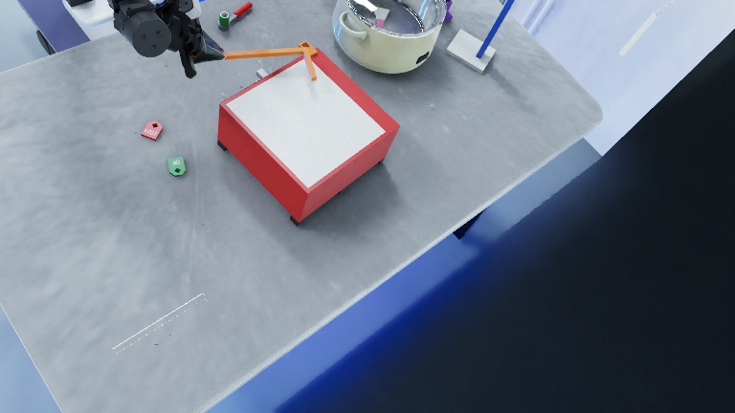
**Find the depth of the bar seen at (260, 54).**
1.165 m

**Depth reading at the chest seen at (282, 141)?**
1.125 m

**Find the distance between the beige pot seen at (412, 54) and the camera.**
1.379 m

**Verify: the stand seen at (475, 57) has smaller depth from the camera than the point at (1, 246). Yes or no?**
no

**I'm checking: the point at (141, 151) further than 0.5 m from the camera? Yes or no?**
yes

**What depth would a depth sensor at the camera report for the point at (58, 325)?**
1.007 m

**is the point at (463, 205) further away than 1 m from cam
Yes or no?**
yes

